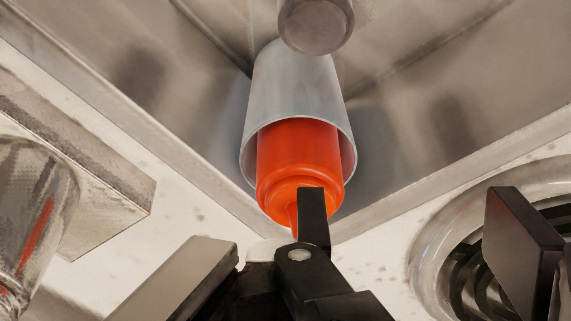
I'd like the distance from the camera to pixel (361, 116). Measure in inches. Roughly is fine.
12in

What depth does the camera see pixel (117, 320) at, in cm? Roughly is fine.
9cm

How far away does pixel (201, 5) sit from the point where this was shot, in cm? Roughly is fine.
27cm

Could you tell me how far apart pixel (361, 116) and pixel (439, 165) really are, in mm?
56mm

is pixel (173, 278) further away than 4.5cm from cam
yes

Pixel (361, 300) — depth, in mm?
98mm

